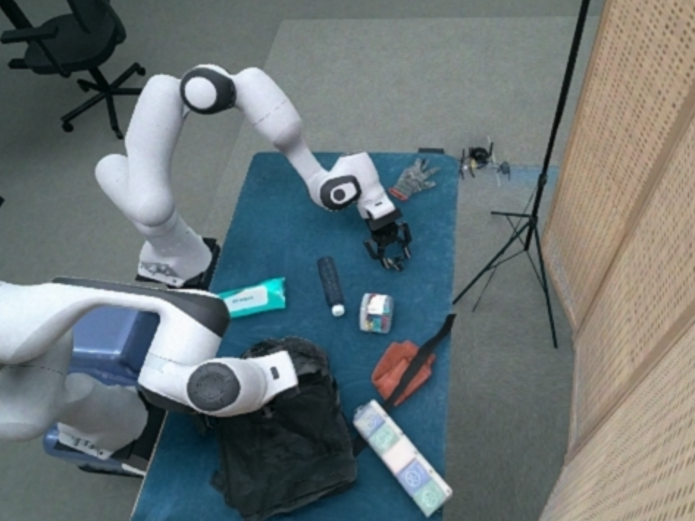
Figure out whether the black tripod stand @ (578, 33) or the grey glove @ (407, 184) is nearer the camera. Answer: Pretty sure it's the black tripod stand.
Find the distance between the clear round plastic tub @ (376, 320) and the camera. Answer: Estimated at 1.34 meters.
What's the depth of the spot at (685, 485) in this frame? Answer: It's about 0.49 meters away.
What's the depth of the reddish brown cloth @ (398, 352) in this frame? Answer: The camera is 1.36 meters from the reddish brown cloth @ (398, 352).
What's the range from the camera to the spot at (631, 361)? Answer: The camera is 1.19 meters from the spot at (631, 361).
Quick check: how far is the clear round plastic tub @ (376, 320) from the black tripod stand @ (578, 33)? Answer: Around 0.95 meters, point to point.
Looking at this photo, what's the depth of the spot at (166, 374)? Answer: Roughly 0.78 meters from the viewpoint.
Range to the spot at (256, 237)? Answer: 1.66 meters or so.
